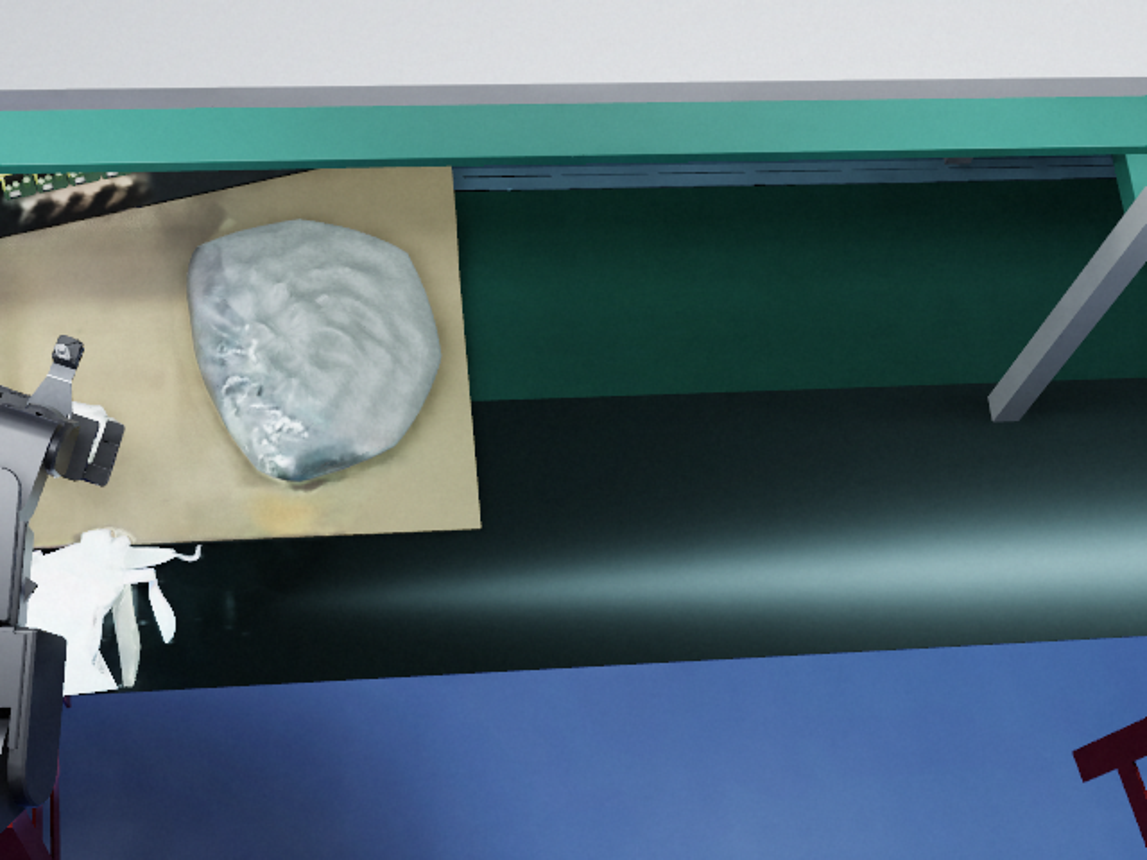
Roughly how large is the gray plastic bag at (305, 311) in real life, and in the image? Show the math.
True span: about 29.6 cm
Edges: (276, 222), (356, 463)
Span in pixels = sqrt((356 - 276)^2 + (463 - 222)^2) = 254 px
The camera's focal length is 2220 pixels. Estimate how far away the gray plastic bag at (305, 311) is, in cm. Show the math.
Distance from the camera = focal length * true span / span in pixels = 2220 * 29.6 / 254 = 258.7 cm
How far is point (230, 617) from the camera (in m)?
2.364
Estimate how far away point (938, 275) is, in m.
2.654
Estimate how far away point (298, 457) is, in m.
2.396
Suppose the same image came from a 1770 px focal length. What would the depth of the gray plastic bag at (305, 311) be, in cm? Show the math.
Distance from the camera = focal length * true span / span in pixels = 1770 * 29.6 / 254 = 206.3 cm
